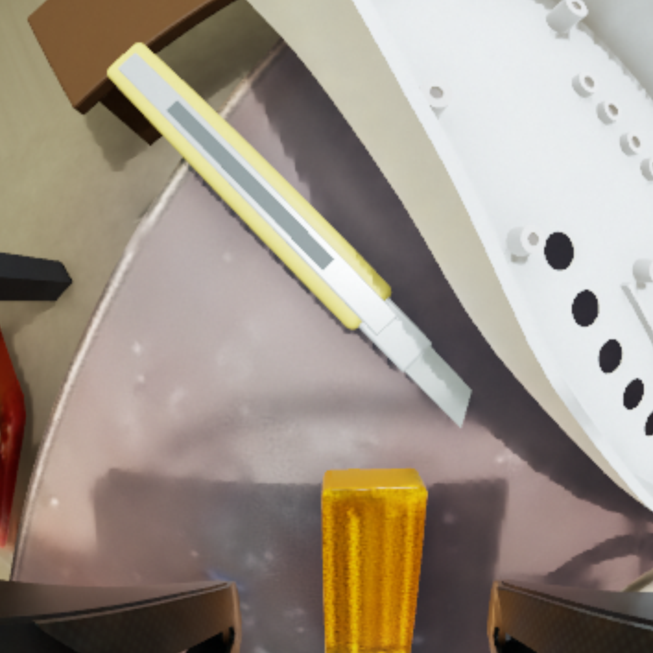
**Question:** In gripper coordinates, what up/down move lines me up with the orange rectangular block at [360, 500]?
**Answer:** 0.025 m up.

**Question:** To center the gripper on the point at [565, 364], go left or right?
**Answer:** Right.

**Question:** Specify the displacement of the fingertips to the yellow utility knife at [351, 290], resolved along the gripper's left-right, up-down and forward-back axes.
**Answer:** 0.003 m to the left, 0.071 m up and 0.007 m forward.

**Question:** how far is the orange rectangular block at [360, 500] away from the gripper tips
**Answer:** 0.028 m.

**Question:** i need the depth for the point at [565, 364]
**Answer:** 0.085 m.

